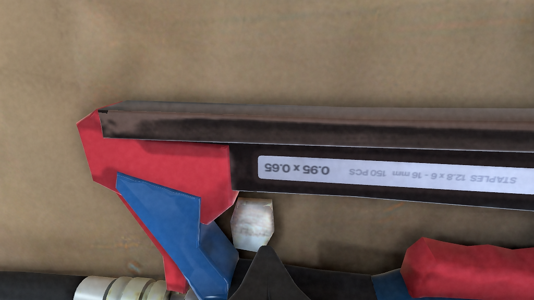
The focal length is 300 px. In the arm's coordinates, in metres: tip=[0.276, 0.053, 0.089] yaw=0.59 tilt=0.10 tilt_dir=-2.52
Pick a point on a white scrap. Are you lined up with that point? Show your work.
White scrap: at (250, 237)
Going straight down, the gripper lands at: (269, 232)
Offset right in the picture: about -0.008 m
Offset up in the picture: about -0.003 m
Picture right, in the arm's axes = (cos(yaw), sin(yaw)) = (cos(0.59), sin(0.59)) = (0.831, 0.556)
Picture up, in the arm's axes = (-sin(yaw), cos(yaw)) = (-0.556, 0.831)
Move = offset right * picture right + offset up * picture up = -0.008 * (0.831, 0.556) + (-0.003) * (-0.556, 0.831) = (-0.005, -0.007) m
Target = tip + move = (0.276, 0.053) + (-0.005, -0.007) = (0.271, 0.046) m
Length of the move = sqrt((-0.005)^2 + (-0.007)^2) = 0.009 m
Lined up (within 0.02 m)? 0.009 < 0.02, so yes
